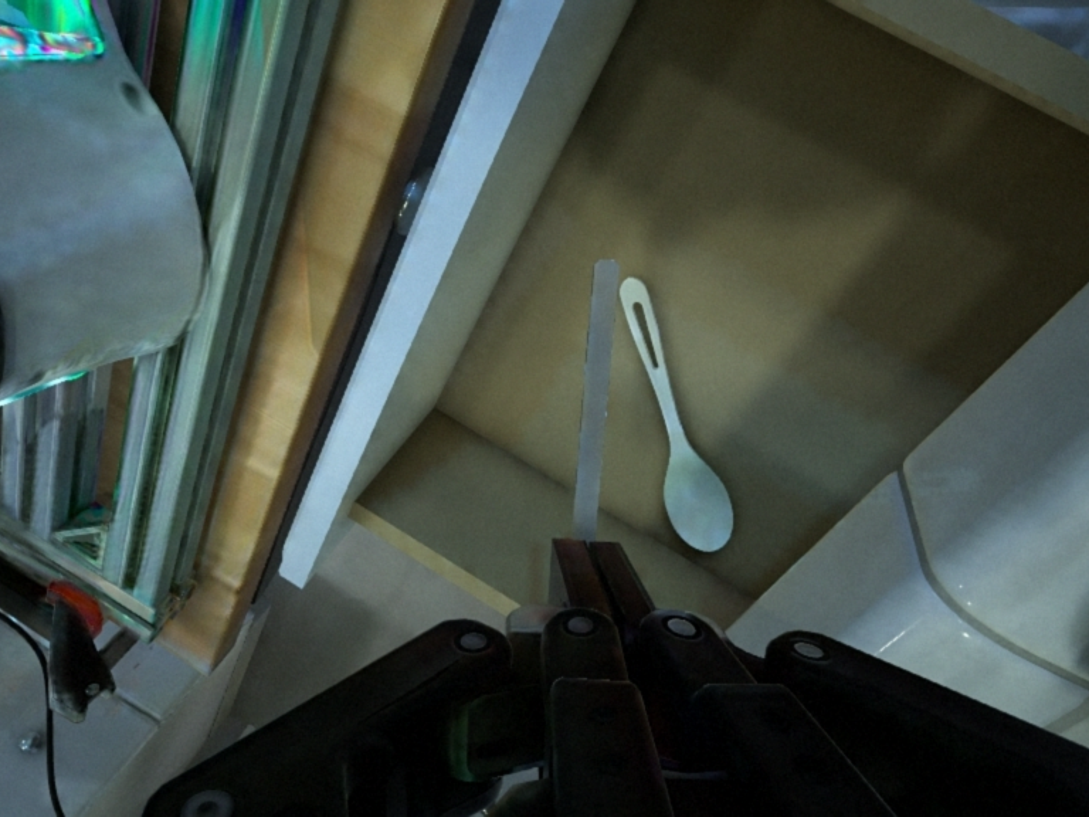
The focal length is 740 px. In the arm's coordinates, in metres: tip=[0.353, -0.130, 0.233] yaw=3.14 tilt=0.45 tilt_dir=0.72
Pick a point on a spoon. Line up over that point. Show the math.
Spoon: at (688, 497)
Where the gripper would land: (680, 285)
Error right in the picture ≈ 0.024 m
Error up in the picture ≈ -0.114 m
Picture right, in the arm's axes = (cos(yaw), sin(yaw)) = (cos(3.14), sin(3.14)) = (-1.000, 0.002)
Picture up, in the arm's axes = (-sin(yaw), cos(yaw)) = (-0.002, -1.000)
Move = error right * picture right + error up * picture up = 0.024 * (-1.000, 0.002) + (-0.114) * (-0.002, -1.000) = (-0.024, 0.114) m
New position = tip + move = (0.353, -0.130) + (-0.024, 0.114) = (0.329, -0.016) m
Length of the move = sqrt((-0.024)^2 + 0.114^2) = 0.116 m
Lined up before moving (within 0.02 m)? 0.116 >= 0.02, so no
